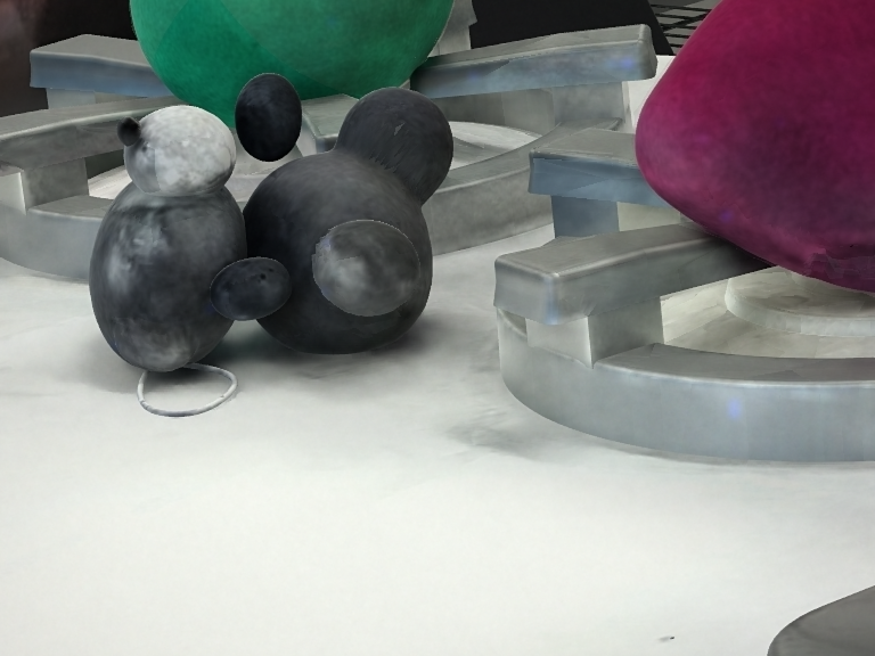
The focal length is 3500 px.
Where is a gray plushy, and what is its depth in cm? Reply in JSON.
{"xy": [289, 252], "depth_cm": 57.8}
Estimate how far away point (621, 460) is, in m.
0.519
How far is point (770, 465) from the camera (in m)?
0.510
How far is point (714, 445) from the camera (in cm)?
51.5
